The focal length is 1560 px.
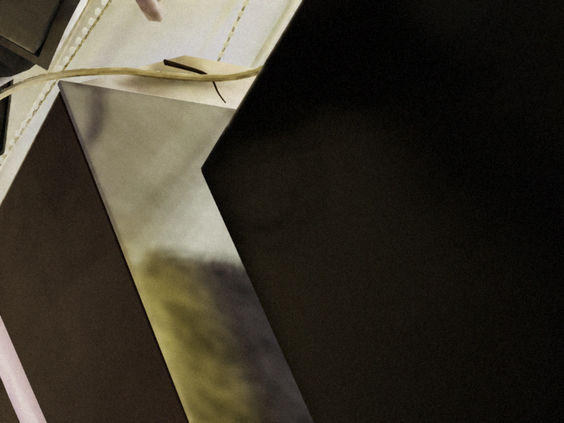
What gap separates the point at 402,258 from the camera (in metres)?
0.529

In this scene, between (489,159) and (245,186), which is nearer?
(489,159)

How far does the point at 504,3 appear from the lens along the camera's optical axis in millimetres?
503

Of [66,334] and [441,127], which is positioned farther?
[66,334]

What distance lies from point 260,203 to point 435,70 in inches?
4.26

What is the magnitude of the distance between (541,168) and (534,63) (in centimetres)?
3.4

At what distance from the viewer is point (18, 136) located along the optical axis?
0.936m

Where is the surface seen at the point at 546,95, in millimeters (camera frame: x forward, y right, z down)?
(481, 81, -36)

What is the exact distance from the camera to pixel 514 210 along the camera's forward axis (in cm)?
48.6

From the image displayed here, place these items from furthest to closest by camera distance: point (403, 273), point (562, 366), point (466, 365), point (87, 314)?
1. point (87, 314)
2. point (403, 273)
3. point (466, 365)
4. point (562, 366)

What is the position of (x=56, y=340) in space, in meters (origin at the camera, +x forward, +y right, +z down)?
(0.668, -0.096, 0.055)

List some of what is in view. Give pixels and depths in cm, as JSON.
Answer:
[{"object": "cable", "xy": [71, 71], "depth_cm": 69.3}]

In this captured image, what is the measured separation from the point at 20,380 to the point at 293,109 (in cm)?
18.6

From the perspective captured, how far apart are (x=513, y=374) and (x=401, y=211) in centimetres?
8.0

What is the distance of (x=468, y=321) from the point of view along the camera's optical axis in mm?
497

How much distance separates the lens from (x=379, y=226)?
541 mm

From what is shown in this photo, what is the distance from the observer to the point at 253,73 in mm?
750

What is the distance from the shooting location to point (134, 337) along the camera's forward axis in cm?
61.4
